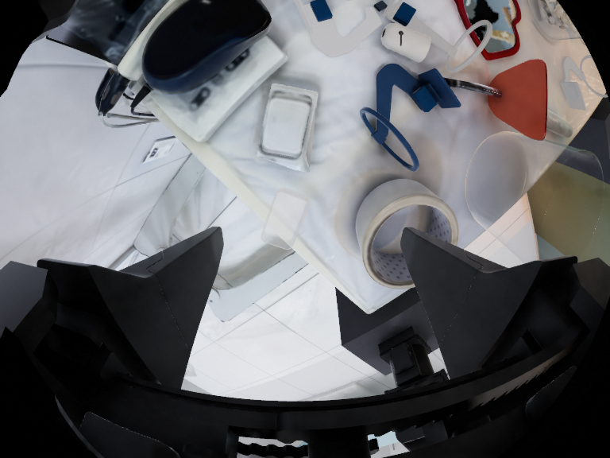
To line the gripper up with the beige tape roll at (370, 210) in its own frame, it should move 5.2 cm to the right and 2.1 cm down.
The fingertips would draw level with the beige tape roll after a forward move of 8.3 cm.
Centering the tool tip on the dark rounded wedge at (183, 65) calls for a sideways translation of 8.9 cm to the left.
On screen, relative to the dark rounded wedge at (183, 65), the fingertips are lower.
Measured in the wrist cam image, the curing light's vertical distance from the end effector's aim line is 8.7 cm up.
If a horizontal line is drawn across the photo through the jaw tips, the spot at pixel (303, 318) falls below it.
